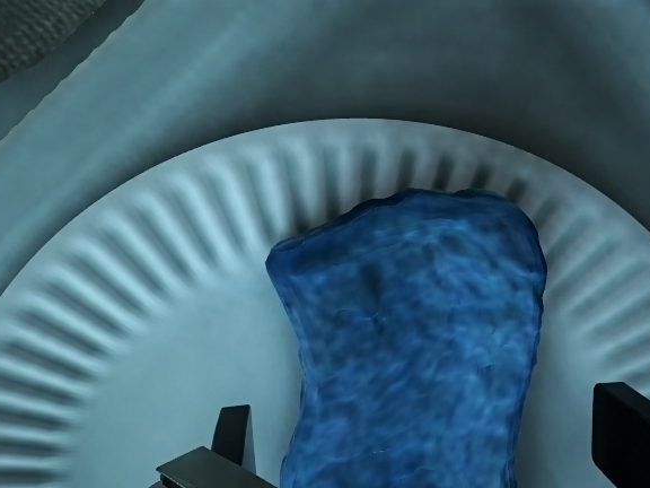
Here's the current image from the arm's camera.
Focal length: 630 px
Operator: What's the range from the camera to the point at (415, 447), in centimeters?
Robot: 16.4 cm
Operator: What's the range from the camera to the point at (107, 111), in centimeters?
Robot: 15.4 cm
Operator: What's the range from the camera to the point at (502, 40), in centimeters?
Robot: 16.4 cm
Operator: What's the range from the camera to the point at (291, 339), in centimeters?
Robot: 17.2 cm
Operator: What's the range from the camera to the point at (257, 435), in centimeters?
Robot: 17.6 cm
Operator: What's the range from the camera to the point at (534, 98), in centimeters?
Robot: 16.7 cm
